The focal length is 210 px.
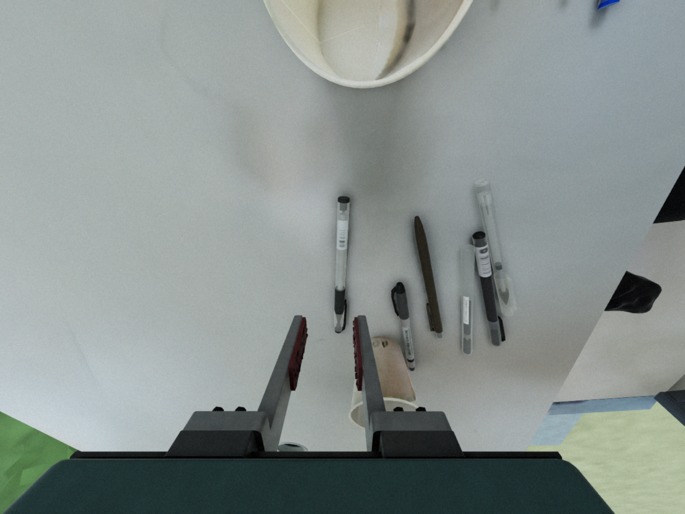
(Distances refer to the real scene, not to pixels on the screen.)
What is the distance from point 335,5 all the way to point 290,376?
19.1 centimetres

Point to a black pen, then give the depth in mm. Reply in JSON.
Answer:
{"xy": [494, 318], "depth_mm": 209}

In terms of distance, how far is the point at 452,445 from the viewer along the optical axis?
0.064 meters

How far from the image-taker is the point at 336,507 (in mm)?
50

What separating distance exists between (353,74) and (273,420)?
7.01 inches

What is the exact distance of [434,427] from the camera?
0.226 ft

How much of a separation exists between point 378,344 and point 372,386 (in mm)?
152

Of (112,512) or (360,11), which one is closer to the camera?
(112,512)

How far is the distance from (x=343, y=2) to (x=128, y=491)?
8.11 inches

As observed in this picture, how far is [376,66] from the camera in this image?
0.403 feet

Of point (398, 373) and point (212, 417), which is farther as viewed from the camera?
point (398, 373)

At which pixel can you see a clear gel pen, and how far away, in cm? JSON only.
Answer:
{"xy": [338, 308], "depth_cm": 21.5}

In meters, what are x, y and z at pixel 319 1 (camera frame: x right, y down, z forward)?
(-0.012, -0.132, 0.111)

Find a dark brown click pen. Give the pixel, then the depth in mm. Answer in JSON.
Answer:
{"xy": [438, 326], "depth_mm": 220}

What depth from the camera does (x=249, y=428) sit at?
6.9cm

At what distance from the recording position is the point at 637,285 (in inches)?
13.97

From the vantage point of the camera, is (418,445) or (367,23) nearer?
(418,445)

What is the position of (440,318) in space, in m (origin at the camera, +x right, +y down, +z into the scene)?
(0.099, 0.063, 0.216)

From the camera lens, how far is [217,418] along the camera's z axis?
0.234 feet

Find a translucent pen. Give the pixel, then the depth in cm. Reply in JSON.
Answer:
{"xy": [469, 319], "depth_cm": 21.2}

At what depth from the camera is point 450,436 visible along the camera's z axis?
67 millimetres
